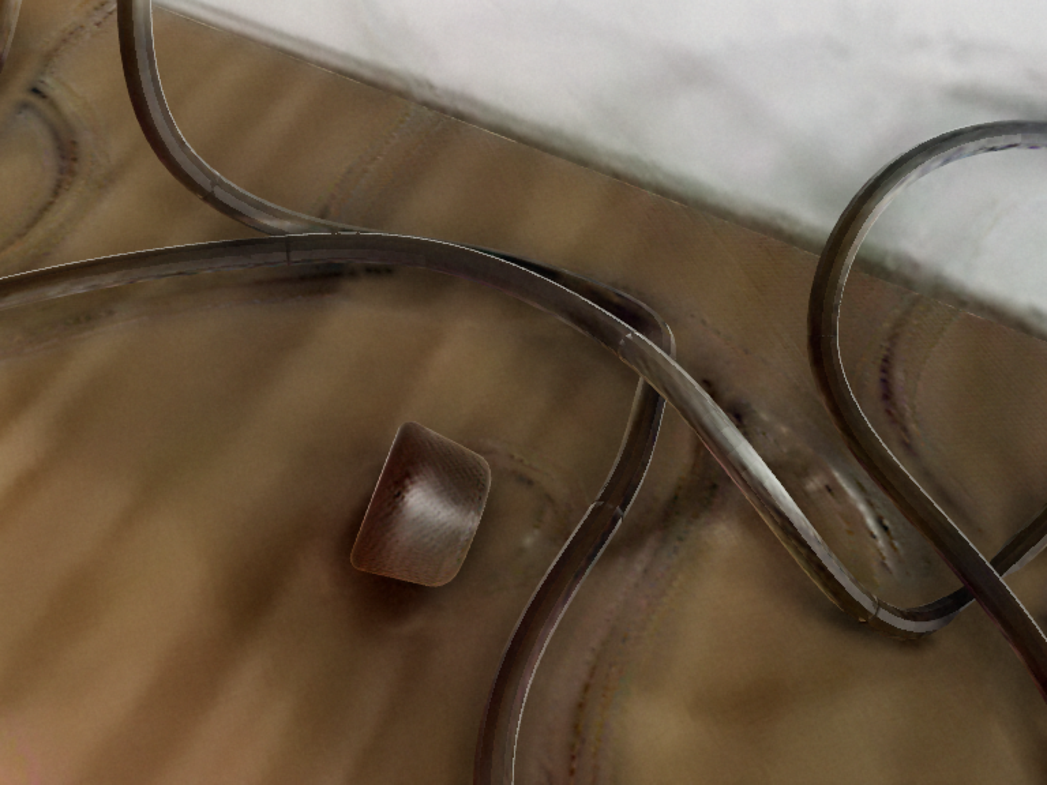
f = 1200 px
the small brown cap width	0.017 m
the small brown cap or the hair straightener cord in front	the small brown cap
